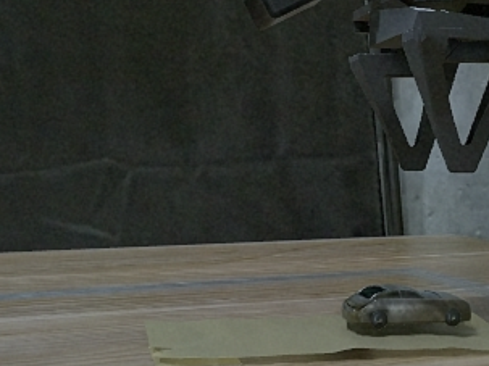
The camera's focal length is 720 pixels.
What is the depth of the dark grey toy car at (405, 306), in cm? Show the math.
Real size ≈ 7.3 cm
Opposite edges: (342, 306), (470, 306)
Apparent size = 470 - 342 = 128 px
Distance = focal length · real size / apparent size = 720 · 7.3 / 128 = 41.1 cm
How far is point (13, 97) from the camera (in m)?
0.822
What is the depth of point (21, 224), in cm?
81.5
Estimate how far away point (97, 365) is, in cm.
36.4
